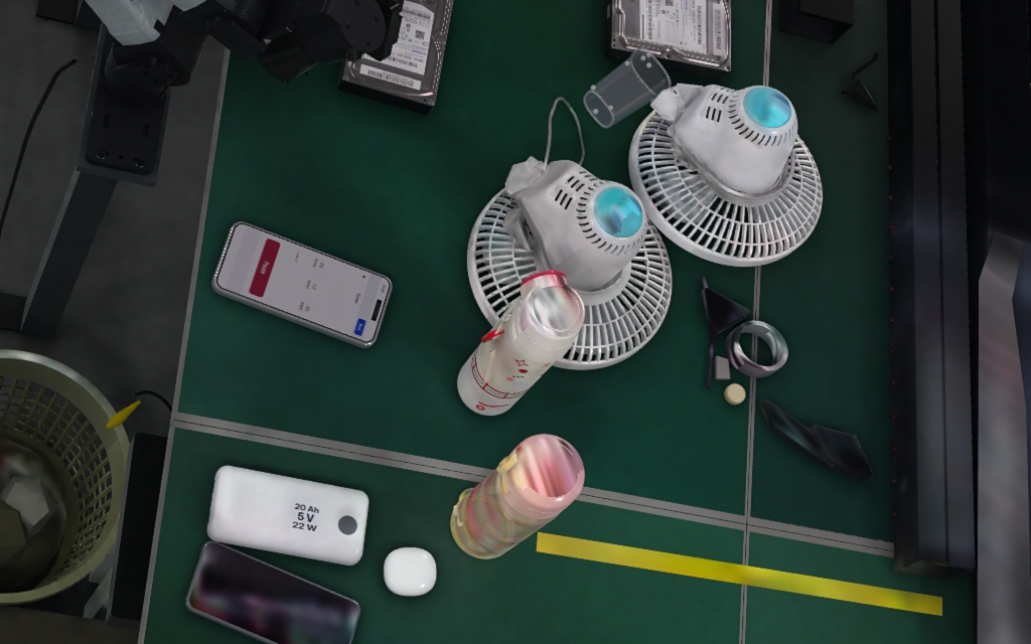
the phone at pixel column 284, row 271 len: 0.17 m
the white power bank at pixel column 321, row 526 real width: 0.07 m
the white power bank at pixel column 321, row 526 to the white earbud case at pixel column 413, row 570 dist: 0.10 m
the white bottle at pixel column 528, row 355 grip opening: 0.07 m
